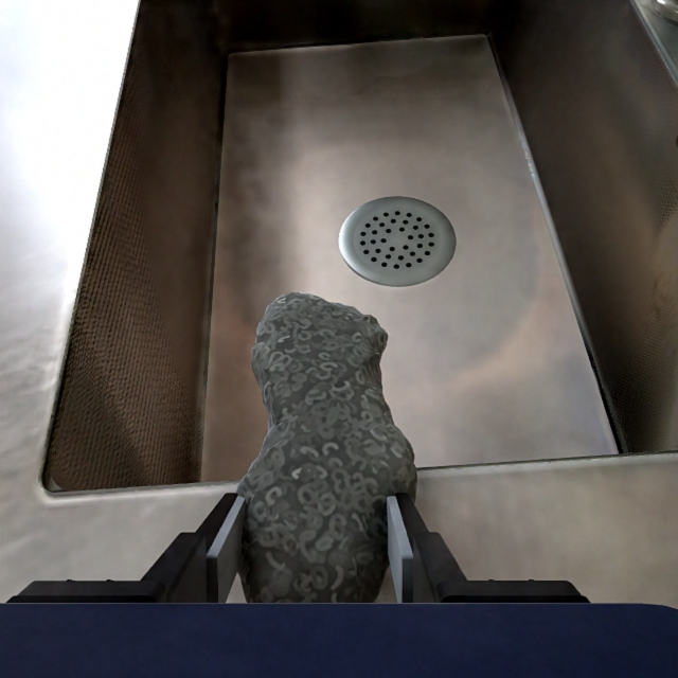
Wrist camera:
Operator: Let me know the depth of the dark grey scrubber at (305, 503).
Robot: 18.9 centimeters
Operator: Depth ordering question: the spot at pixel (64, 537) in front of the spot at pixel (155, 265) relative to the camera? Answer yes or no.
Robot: yes
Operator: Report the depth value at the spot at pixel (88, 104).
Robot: 37.6 centimeters
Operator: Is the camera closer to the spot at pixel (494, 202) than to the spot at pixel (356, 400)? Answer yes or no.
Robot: no
